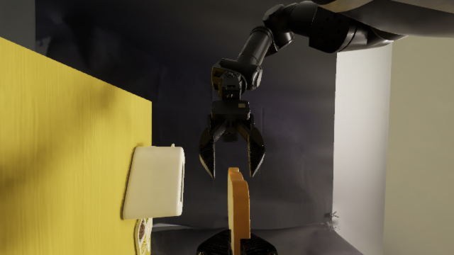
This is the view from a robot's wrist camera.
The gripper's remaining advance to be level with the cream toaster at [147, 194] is 0.326 metres.
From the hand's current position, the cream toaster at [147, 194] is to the left.
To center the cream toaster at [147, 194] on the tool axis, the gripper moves 0.248 metres to the left and 0.068 metres down.
